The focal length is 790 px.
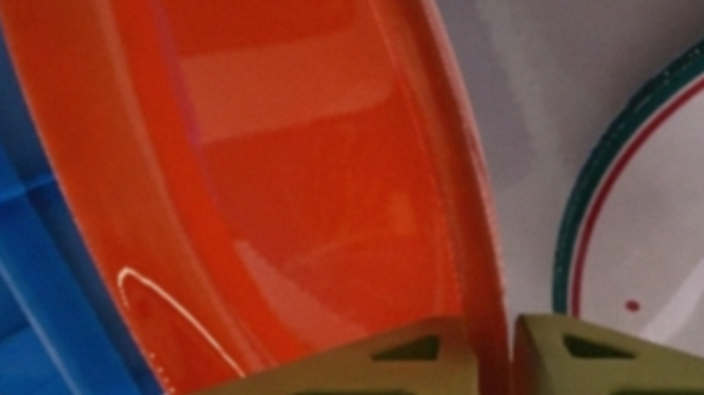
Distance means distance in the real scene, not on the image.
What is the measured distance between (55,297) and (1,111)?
5.5 centimetres

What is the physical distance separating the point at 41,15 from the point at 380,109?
0.105m

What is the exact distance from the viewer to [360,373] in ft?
0.215

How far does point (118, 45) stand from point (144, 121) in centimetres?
1.6

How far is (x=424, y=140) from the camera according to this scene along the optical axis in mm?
65

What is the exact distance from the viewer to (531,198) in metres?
0.206

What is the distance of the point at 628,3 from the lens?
0.529 ft

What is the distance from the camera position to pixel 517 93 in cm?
19.4

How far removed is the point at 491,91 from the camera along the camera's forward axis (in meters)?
0.201

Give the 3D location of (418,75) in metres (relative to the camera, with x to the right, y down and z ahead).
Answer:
(0.005, -0.010, 0.063)

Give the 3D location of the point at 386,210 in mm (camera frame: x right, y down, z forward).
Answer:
(5, 2, 106)

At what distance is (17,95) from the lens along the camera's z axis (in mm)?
240

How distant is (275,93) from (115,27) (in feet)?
0.202

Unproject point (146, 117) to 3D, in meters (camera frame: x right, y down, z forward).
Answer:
(-0.042, -0.016, 0.175)

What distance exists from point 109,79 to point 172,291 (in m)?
0.048

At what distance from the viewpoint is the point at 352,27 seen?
9.8cm

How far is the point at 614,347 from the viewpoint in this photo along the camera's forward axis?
0.226 ft
